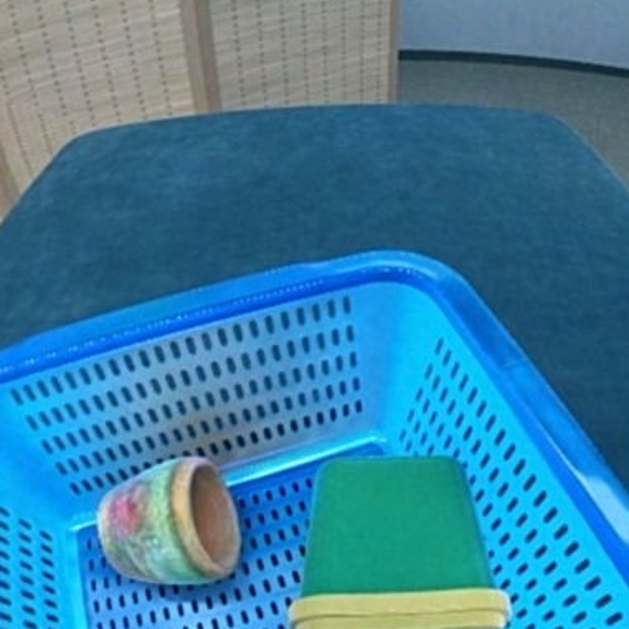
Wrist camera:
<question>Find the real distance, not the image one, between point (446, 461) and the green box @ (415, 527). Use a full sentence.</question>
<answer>The actual distance between point (446, 461) and the green box @ (415, 527) is close to 3.3 centimeters.</answer>
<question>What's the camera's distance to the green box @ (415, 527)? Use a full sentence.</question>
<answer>Looking through the camera, the green box @ (415, 527) is about 15.9 centimeters away.</answer>
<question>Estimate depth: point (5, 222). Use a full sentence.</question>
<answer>Seen from the camera, point (5, 222) lies at a depth of 50.9 centimeters.</answer>
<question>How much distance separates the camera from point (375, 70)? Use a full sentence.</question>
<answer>Point (375, 70) has a depth from the camera of 122.1 centimeters.</answer>
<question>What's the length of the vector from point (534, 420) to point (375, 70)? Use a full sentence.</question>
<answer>A straight line from point (534, 420) to point (375, 70) would be 125.4 centimeters long.</answer>
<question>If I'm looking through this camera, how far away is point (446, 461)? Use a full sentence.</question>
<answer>Looking through the camera, point (446, 461) is about 18.2 centimeters away.</answer>
